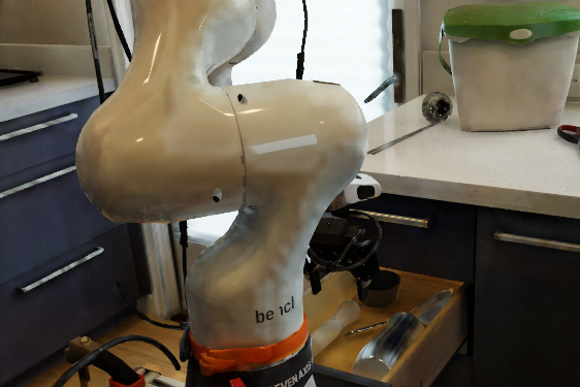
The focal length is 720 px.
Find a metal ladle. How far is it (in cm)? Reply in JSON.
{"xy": [431, 104], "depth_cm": 156.4}
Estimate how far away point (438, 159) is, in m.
1.309
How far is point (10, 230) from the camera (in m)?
2.130
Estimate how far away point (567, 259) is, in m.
1.155
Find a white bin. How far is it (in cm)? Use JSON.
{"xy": [525, 87], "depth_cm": 140.6}
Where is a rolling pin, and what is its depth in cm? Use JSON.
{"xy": [336, 323], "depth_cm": 132.9}
